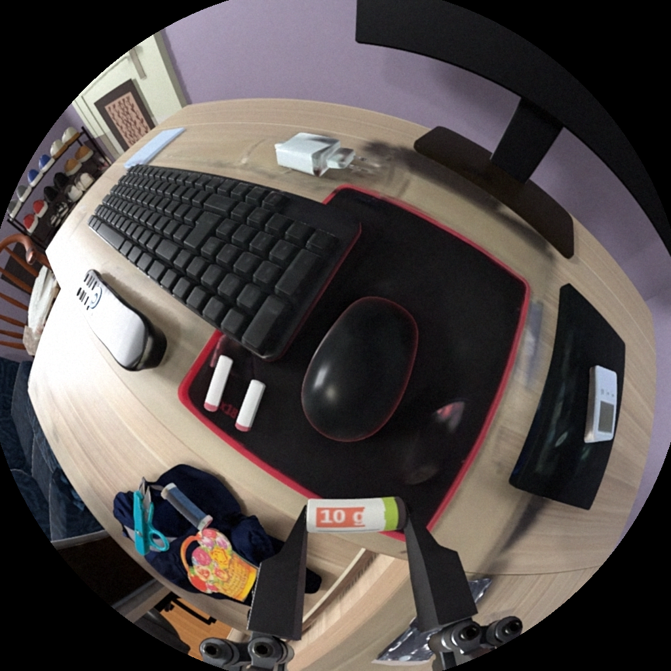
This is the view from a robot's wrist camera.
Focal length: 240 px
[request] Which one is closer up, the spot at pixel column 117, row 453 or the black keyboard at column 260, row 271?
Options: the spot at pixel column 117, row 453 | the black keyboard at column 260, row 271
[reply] the black keyboard at column 260, row 271
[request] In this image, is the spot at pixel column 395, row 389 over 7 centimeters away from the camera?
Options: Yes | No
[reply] Yes
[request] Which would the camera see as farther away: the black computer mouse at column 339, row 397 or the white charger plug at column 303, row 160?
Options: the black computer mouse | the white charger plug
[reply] the white charger plug
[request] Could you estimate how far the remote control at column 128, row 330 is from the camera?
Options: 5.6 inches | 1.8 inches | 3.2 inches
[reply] 5.6 inches
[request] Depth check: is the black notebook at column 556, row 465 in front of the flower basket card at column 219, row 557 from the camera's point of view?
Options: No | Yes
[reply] Yes
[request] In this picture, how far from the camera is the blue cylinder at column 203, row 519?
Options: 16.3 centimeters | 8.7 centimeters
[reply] 16.3 centimeters
